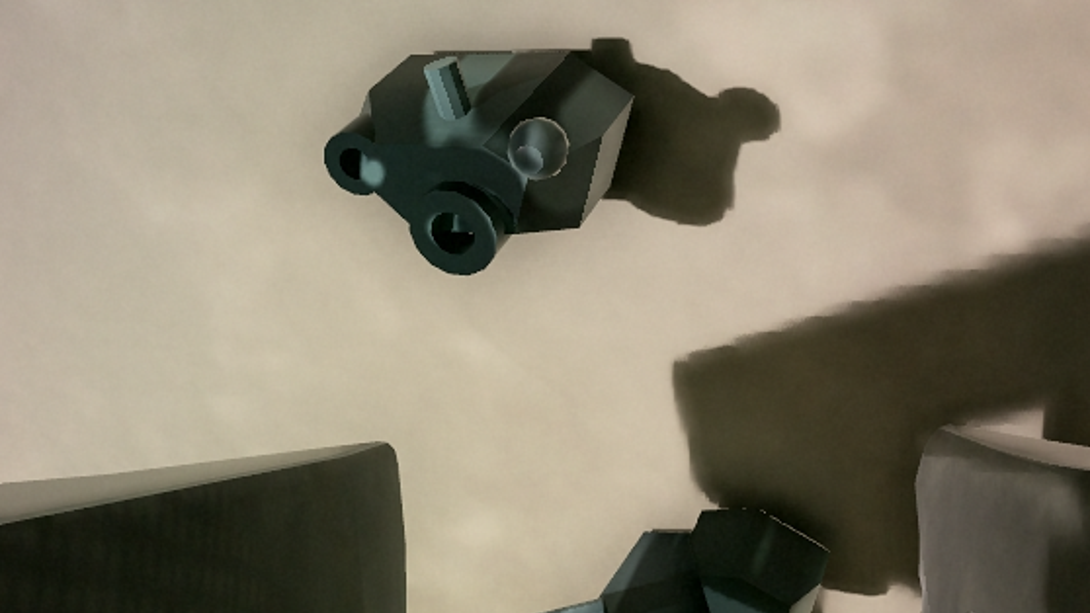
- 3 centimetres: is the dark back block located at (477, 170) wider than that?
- no
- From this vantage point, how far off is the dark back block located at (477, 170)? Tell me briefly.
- The distance from the camera to the dark back block located at (477, 170) is 8.7 centimetres.
